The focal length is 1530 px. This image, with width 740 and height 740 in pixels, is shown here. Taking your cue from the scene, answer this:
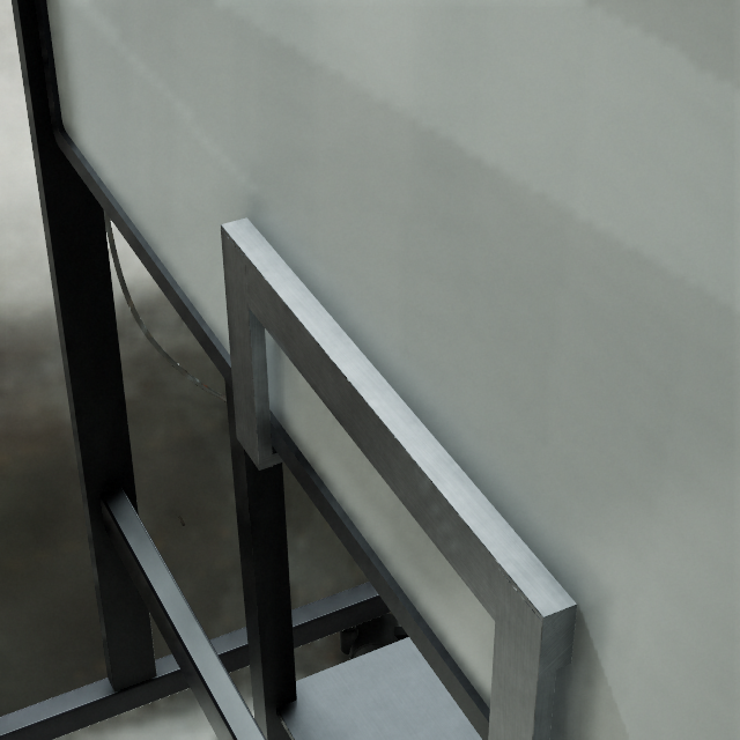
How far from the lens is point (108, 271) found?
1136 mm

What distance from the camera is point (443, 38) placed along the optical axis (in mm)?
507

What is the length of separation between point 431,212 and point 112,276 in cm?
157.8

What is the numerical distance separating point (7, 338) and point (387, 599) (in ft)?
4.508

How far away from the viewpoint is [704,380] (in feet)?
1.388

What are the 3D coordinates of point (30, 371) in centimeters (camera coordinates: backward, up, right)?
(-191.8, -0.2, -42.5)

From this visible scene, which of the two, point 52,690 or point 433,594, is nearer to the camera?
point 433,594

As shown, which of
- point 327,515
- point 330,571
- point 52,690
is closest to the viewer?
point 327,515

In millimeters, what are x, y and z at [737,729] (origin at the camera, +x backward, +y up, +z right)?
(-457, -107, 110)

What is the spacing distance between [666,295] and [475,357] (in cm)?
13.1

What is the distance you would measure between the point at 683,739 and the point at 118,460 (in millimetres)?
813

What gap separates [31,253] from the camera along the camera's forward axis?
213.1cm

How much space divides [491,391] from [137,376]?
4.599ft

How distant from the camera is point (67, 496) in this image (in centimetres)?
173.3

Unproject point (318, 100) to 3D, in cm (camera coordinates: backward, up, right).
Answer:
(-61.8, 10.9, -2.1)

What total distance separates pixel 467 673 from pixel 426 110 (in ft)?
0.798

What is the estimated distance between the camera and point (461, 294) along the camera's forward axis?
1.795 ft

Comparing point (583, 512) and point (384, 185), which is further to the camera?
point (384, 185)

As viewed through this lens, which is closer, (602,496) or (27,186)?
(602,496)

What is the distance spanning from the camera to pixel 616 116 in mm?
427

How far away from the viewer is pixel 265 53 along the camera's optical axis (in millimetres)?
658

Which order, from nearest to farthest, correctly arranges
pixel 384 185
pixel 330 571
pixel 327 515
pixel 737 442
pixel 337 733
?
1. pixel 737 442
2. pixel 384 185
3. pixel 327 515
4. pixel 337 733
5. pixel 330 571

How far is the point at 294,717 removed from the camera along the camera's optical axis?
131.7 cm
